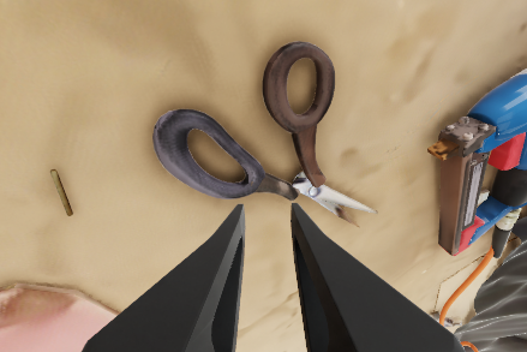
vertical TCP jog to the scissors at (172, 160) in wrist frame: up by 1.7cm
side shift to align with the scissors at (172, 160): left by 5.2cm
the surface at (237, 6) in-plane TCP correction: left by 1.5cm; up by 9.0cm
